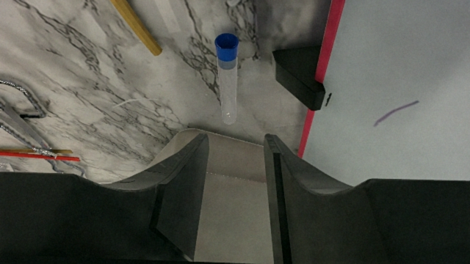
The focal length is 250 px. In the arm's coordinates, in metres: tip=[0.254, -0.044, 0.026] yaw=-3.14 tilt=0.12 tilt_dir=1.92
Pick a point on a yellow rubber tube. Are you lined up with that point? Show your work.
Yellow rubber tube: at (145, 37)
Where the gripper would land: (237, 73)
Gap right in the picture ≈ -0.048 m
Gap up in the picture ≈ 0.036 m
Picture right, in the arm's axes = (cos(yaw), sin(yaw)) = (cos(-3.14), sin(-3.14)) = (-1.000, -0.002)
Picture up, in the arm's axes = (-sin(yaw), cos(yaw)) = (0.002, -1.000)
Move = gap right × picture right + gap up × picture up = -0.048 × (-1.000, -0.002) + 0.036 × (0.002, -1.000) = (0.048, -0.036) m
Target = tip + move = (0.254, -0.044) + (0.048, -0.036) = (0.302, -0.080) m
Length of the move = √(0.048² + (-0.036)²) = 0.060 m
Lined up (within 0.02 m)? 0.060 ≥ 0.02, so no
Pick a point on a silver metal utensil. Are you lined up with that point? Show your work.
Silver metal utensil: at (40, 108)
Where the gripper would land: (237, 73)
Gap right in the picture ≈ -0.152 m
Gap up in the picture ≈ -0.027 m
Picture right, in the arm's axes = (cos(yaw), sin(yaw)) = (cos(-3.14), sin(-3.14)) = (-1.000, -0.002)
Picture up, in the arm's axes = (-sin(yaw), cos(yaw)) = (0.002, -1.000)
Move = gap right × picture right + gap up × picture up = -0.152 × (-1.000, -0.002) + (-0.027) × (0.002, -1.000) = (0.152, 0.027) m
Target = tip + move = (0.254, -0.044) + (0.152, 0.027) = (0.406, -0.017) m
Length of the move = √(0.152² + 0.027²) = 0.154 m
Lined up (within 0.02 m)? 0.154 ≥ 0.02, so no
